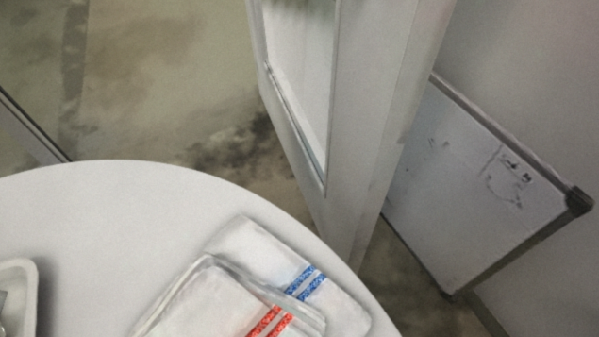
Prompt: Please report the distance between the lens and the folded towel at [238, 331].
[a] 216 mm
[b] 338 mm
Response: [b] 338 mm

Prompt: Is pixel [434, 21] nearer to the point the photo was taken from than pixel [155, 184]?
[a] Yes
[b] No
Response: [a] Yes

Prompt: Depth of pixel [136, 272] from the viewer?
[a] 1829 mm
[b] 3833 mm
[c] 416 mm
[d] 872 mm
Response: [c] 416 mm

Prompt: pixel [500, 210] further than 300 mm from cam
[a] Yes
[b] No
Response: [a] Yes

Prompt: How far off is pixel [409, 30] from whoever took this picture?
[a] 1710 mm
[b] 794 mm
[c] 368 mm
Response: [c] 368 mm

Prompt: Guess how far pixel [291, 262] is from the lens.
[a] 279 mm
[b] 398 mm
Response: [b] 398 mm

